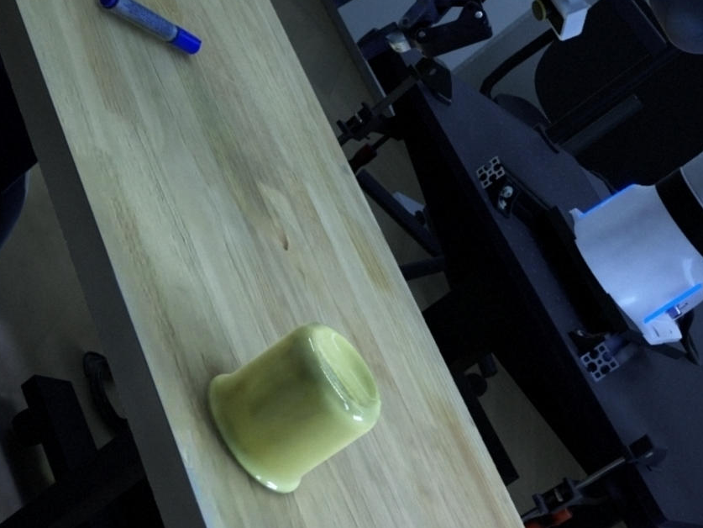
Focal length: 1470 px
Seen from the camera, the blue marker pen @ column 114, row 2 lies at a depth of 1.27 m.
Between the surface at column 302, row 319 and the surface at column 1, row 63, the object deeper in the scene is the surface at column 1, row 63.
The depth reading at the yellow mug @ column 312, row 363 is 0.97 m.
